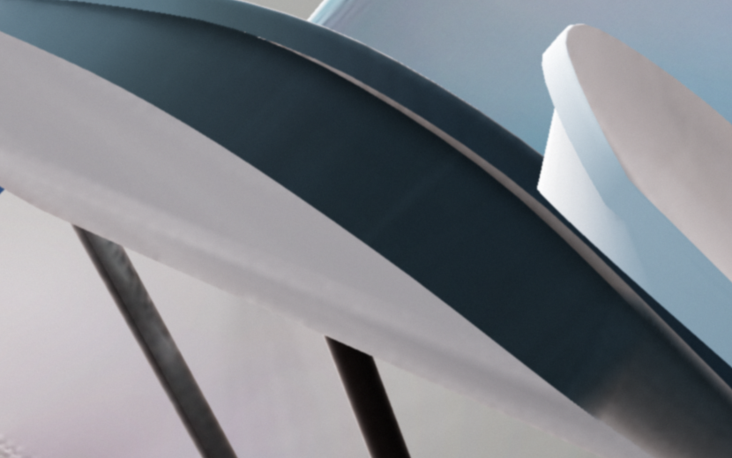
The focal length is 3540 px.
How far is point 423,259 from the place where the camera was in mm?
1009

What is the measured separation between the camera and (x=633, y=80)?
904 millimetres

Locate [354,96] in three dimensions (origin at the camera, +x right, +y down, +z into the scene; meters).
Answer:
(-0.003, -0.036, 0.971)

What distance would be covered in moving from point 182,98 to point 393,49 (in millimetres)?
538

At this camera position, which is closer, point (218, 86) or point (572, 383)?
point (218, 86)

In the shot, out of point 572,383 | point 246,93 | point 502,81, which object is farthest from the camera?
point 502,81

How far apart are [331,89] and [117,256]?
0.77 metres

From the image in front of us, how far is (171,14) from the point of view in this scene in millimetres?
966

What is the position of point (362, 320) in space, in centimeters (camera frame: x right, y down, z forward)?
(-0.1, 3.0, 115.6)

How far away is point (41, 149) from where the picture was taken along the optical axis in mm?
1209

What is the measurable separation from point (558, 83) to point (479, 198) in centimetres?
14.8

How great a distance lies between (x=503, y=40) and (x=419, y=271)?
48.2 cm

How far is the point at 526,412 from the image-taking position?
1.15m

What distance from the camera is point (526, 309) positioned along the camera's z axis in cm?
102.9

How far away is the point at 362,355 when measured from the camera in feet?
5.10

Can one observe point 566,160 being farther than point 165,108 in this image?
No

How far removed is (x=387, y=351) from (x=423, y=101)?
0.819 feet

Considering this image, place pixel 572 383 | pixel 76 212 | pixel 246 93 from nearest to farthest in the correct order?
1. pixel 246 93
2. pixel 572 383
3. pixel 76 212

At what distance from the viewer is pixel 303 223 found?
1.03 m

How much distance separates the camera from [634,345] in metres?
1.04

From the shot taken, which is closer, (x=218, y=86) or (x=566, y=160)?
(x=566, y=160)

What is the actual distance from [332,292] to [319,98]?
169 millimetres

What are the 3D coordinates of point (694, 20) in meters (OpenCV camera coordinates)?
(0.134, -0.085, 1.437)
